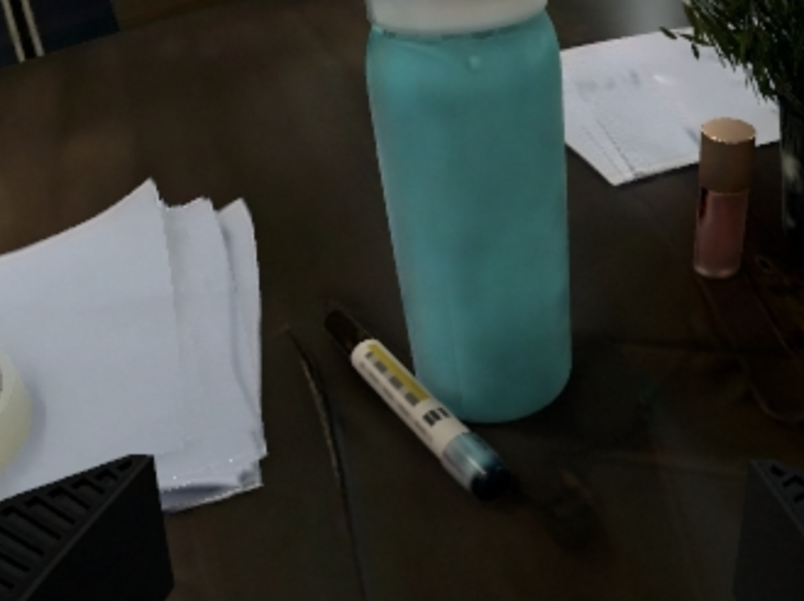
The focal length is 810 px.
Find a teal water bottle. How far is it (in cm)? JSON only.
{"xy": [502, 142], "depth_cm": 26.4}
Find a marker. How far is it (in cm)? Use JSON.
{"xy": [397, 382], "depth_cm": 33.5}
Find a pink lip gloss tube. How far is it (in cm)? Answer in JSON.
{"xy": [719, 240], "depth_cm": 39.2}
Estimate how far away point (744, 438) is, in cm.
31.3
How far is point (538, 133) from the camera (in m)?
0.271
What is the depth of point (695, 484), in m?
0.295
